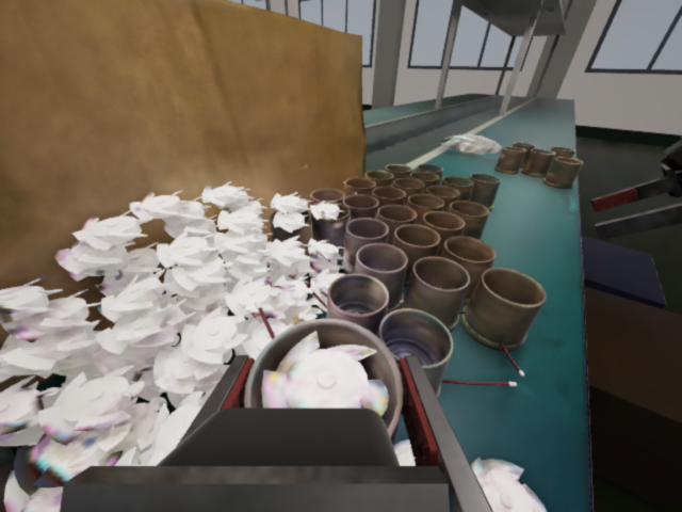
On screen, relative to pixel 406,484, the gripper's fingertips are higher.
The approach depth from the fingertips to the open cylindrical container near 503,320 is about 0.13 m.
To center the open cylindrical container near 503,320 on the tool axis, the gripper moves 0.16 m to the right and 0.05 m down.
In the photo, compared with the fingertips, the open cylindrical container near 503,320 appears higher.
